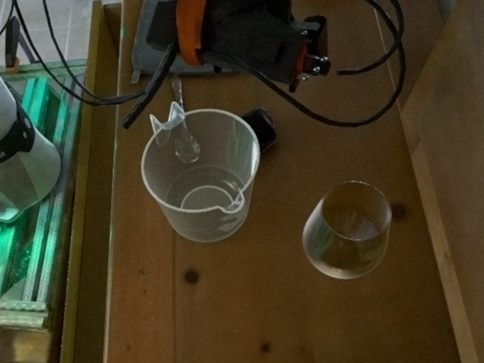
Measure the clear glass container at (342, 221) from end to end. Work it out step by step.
Actual span ≈ 10.7 cm
Opposite edges: (327, 274), (371, 186)
Span in the image = sqrt((371 - 327)^2 + (274 - 186)^2) = 98 px
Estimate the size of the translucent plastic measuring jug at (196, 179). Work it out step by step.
Actual span ≈ 15.4 cm
Opposite edges: (185, 237), (210, 109)
Span in the image = sqrt((210 - 185)^2 + (237 - 109)^2) = 130 px
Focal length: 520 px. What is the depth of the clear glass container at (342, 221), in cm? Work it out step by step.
Depth = focal length * actual span / span in the image = 520 * 10.7 / 98 = 56.8 cm
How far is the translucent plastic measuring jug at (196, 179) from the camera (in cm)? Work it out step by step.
Depth = focal length * actual span / span in the image = 520 * 15.4 / 130 = 61.6 cm
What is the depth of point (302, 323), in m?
0.601
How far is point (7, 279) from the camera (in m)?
0.819
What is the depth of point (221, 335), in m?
0.608
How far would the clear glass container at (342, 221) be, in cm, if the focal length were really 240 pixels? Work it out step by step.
Depth = focal length * actual span / span in the image = 240 * 10.7 / 98 = 26.2 cm
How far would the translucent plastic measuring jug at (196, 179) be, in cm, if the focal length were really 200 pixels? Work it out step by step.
Depth = focal length * actual span / span in the image = 200 * 15.4 / 130 = 23.7 cm
